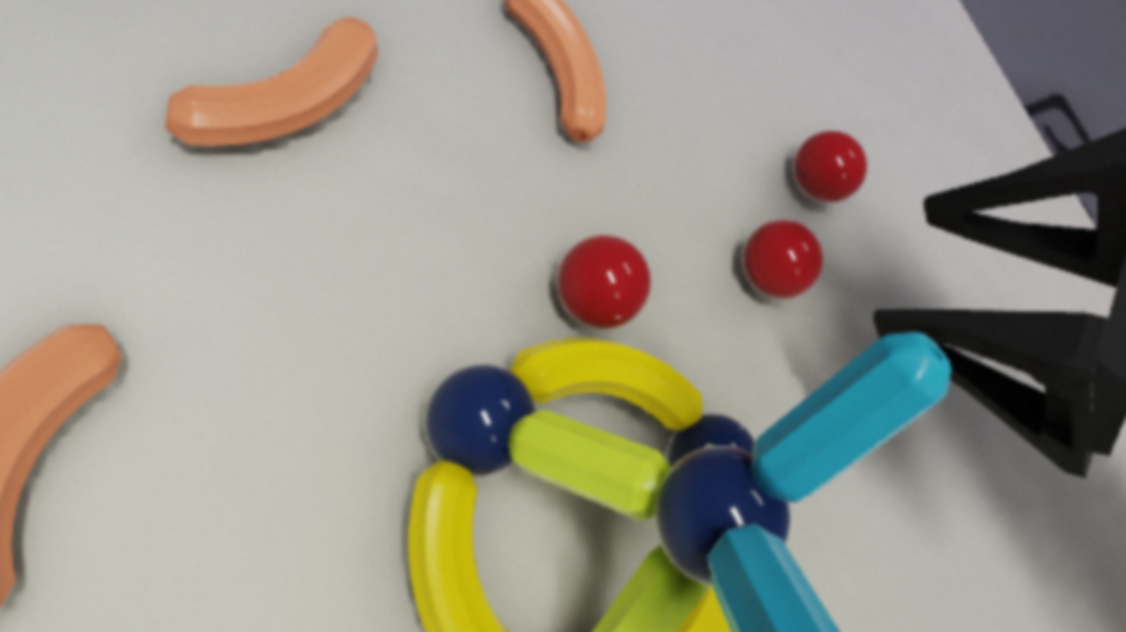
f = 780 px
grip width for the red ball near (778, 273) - 3.4 centimetres.
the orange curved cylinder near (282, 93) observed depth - 24.7 centimetres.
